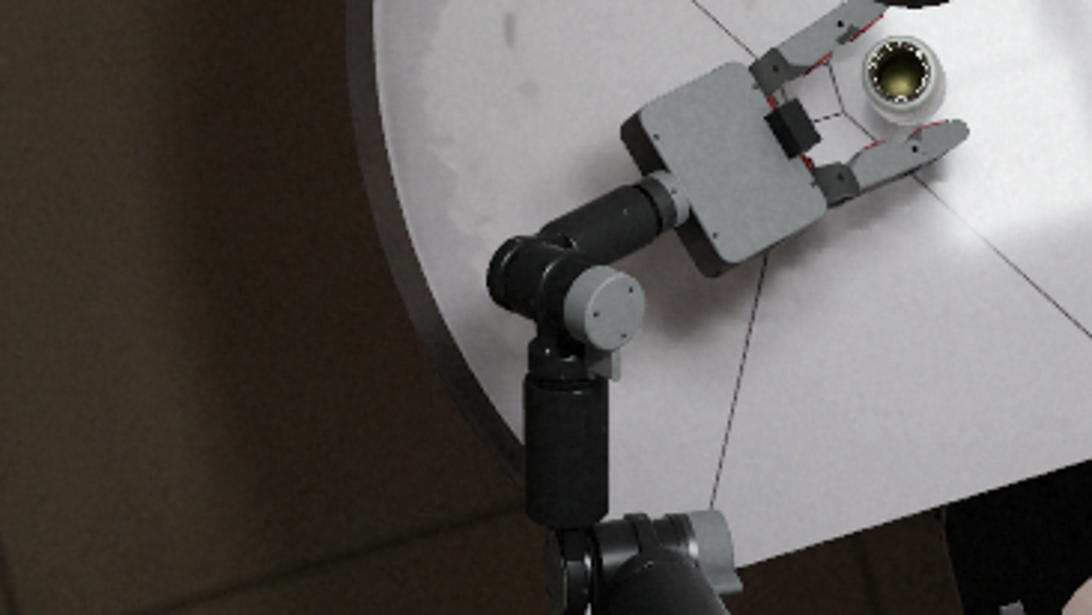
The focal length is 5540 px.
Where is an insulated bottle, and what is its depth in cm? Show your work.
Position in the image: (899, 73)
Endpoints: (863, 80), (945, 80)
Size in the image = 945 - 863 = 82 px
Actual size ~ 6.9 cm
Depth = focal length * actual size / size in the image = 5540 * 6.9 / 82 = 466.2 cm
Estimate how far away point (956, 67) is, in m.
4.60
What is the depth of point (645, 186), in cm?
431.5
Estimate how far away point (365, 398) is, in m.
5.34
